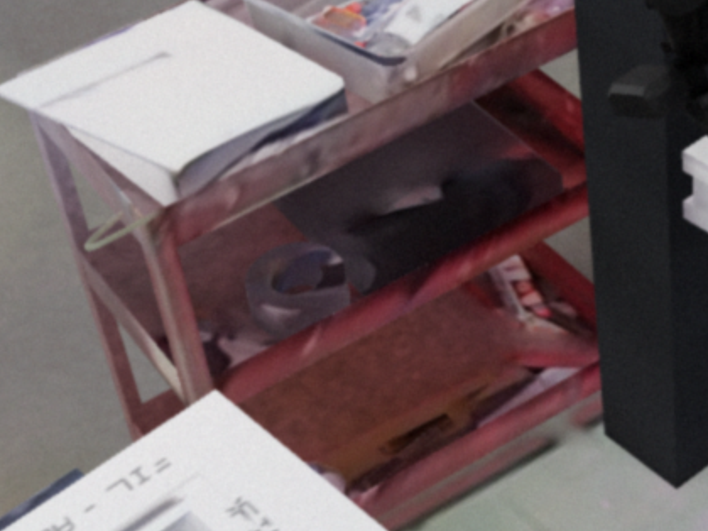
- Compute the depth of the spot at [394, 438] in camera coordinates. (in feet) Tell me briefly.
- 7.8 ft.
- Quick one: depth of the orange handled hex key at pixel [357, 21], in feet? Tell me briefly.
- I'd estimate 6.8 ft.
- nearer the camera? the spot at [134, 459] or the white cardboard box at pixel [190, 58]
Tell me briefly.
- The closer one is the spot at [134, 459].
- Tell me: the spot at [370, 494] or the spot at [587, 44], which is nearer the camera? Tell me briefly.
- That's the spot at [587, 44].
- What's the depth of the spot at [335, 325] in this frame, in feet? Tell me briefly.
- Maybe 6.8 ft.
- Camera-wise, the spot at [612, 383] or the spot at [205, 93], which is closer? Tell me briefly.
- Looks like the spot at [205, 93].
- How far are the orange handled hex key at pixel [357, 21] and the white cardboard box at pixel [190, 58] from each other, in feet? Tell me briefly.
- Just about 0.7 ft.
